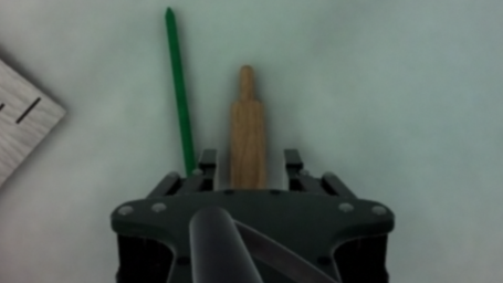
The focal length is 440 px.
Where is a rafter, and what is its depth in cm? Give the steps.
Location: (244, 152)
Endpoints: (231, 127), (263, 127)
Span in the image = 263 − 231 = 32 px
Actual span ≈ 1.7 cm
Distance = focal length × actual span / span in the image = 440 × 1.7 / 32 = 23.4 cm
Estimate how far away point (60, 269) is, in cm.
21.8
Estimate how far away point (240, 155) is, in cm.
22.2
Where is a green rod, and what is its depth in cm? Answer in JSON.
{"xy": [178, 91], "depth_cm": 23.9}
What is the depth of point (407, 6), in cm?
26.3
